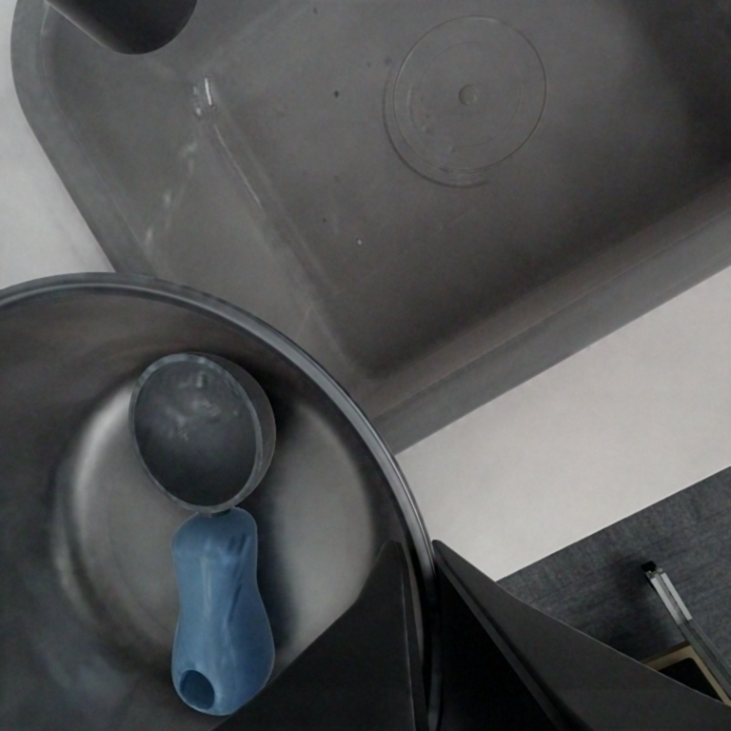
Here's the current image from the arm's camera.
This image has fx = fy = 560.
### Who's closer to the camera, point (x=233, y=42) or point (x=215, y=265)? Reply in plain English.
Depth-wise, of point (x=233, y=42) and point (x=215, y=265), the nearer is point (x=215, y=265).

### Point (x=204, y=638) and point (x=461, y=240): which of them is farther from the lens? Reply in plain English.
Measured from the camera, the farther of point (x=204, y=638) and point (x=461, y=240) is point (x=461, y=240).

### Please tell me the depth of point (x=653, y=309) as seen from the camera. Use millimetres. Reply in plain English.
Seen from the camera, point (x=653, y=309) lies at a depth of 145 mm.

